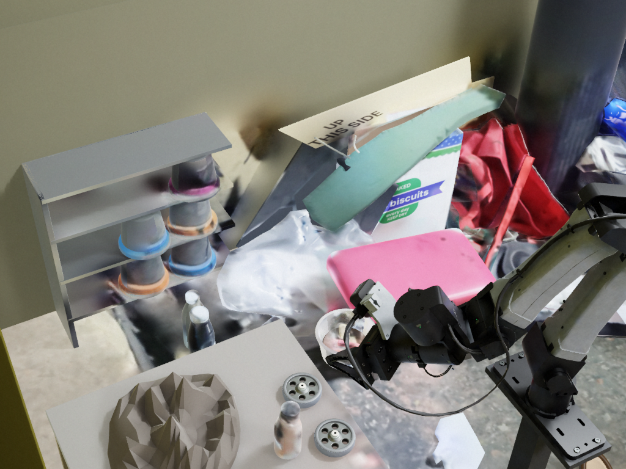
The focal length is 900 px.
What distance separates the grey tapered cylinder at pixel (195, 188) from the camera? In cm, please. Write numbers in words.
one hundred eighty-one centimetres

Let me know the depth of the red cloth bag at pixel (523, 190). In cm, please. Write numbers in words.
two hundred nine centimetres

Please tell me the depth of the green slab at pixel (389, 154) as seen from the camera. In cm, please. Write numbers in words.
one hundred eighty-nine centimetres

